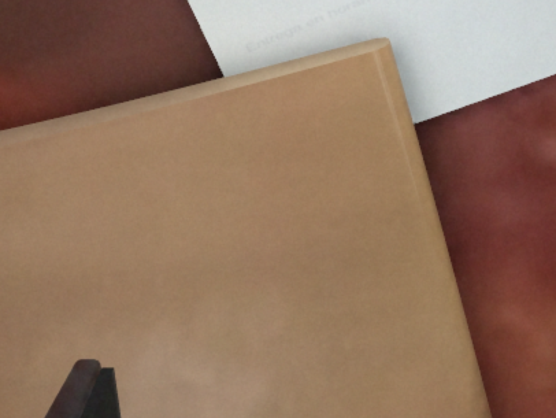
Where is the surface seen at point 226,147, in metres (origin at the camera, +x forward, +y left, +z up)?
(0.237, 0.012, 0.015)

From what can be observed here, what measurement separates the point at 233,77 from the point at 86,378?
10.4cm

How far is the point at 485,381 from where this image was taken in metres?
0.277

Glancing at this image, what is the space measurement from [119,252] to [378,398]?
79 mm

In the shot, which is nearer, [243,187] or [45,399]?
[243,187]

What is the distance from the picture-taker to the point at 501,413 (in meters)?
0.281

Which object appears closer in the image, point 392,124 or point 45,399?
point 392,124

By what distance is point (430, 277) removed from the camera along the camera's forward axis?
9.74 inches

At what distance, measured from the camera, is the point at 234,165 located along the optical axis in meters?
0.239

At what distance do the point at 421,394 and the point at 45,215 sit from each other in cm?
10.9

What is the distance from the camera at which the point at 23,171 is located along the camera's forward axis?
24.5cm

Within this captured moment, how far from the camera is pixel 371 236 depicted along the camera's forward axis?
0.243 metres

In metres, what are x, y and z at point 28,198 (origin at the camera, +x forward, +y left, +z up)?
(0.247, 0.062, 0.003)

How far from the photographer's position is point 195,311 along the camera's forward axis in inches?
10.01

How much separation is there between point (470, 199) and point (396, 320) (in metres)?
0.038

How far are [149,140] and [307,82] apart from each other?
0.135ft

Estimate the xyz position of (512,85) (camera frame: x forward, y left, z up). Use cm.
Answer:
(23.7, -5.9, 3.1)

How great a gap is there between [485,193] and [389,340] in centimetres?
4.7

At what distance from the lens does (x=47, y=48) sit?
0.249 m

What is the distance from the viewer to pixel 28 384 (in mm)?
266
